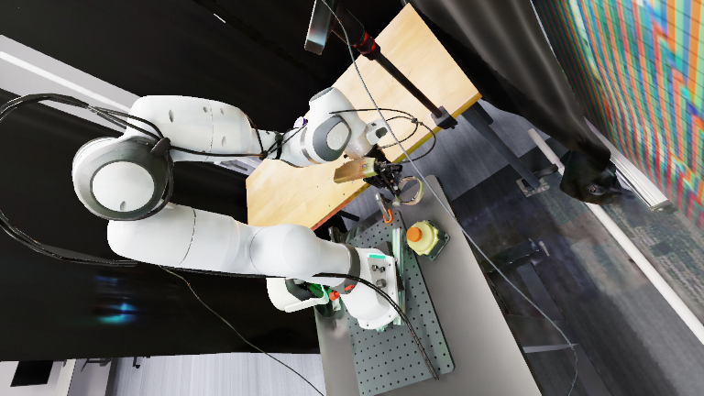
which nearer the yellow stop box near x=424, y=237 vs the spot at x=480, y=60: yellow stop box near x=424, y=237
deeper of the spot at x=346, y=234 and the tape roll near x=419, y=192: spot at x=346, y=234
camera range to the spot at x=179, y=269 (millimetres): 594
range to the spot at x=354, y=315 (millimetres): 851
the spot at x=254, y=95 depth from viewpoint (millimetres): 1696
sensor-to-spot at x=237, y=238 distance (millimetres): 619
